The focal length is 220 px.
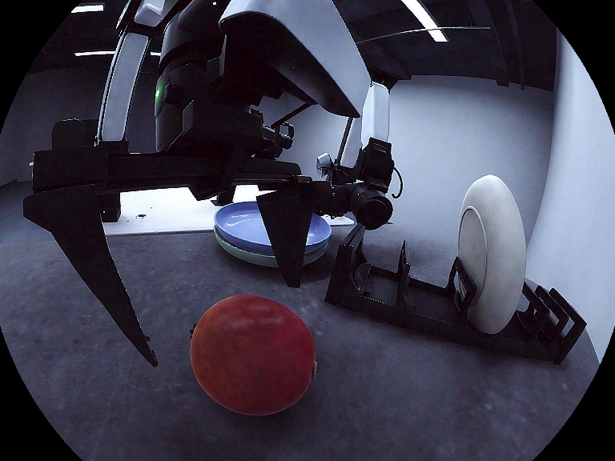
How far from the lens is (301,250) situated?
16.3 centimetres

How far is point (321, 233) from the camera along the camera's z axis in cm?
38.6

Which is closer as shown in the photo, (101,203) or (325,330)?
(325,330)

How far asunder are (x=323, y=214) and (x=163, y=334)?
34.5 cm

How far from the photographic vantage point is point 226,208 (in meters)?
0.38

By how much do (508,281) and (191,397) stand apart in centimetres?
26.8

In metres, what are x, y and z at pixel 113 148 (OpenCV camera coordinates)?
(-0.328, -0.139, 0.255)

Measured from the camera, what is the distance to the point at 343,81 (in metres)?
0.07

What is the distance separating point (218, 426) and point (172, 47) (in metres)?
0.23

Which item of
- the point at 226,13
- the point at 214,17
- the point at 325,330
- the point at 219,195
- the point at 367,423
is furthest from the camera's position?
the point at 219,195

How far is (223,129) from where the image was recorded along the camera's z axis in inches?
3.24

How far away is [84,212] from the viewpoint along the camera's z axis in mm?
43

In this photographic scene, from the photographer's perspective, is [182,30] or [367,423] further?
[367,423]

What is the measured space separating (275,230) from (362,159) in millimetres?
289

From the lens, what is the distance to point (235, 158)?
0.328ft

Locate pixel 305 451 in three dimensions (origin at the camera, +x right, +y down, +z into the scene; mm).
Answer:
(-1, 137, 89)

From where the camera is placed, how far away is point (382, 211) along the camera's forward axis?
36.2cm
